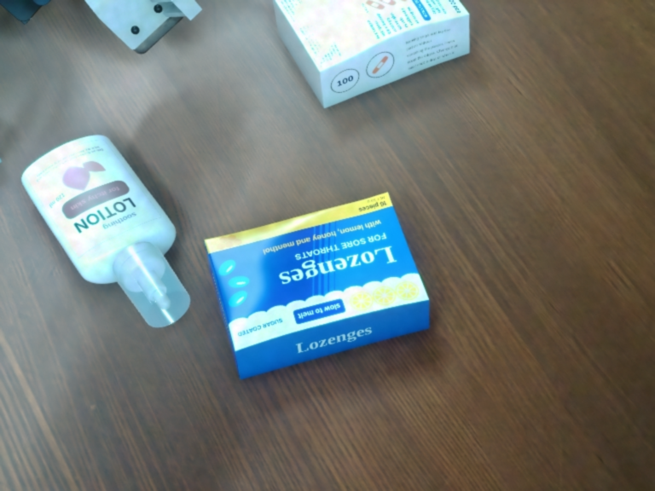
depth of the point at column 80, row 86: 92 cm.
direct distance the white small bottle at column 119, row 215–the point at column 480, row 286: 22 cm.
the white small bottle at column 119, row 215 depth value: 81 cm.
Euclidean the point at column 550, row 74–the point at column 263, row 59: 19 cm.
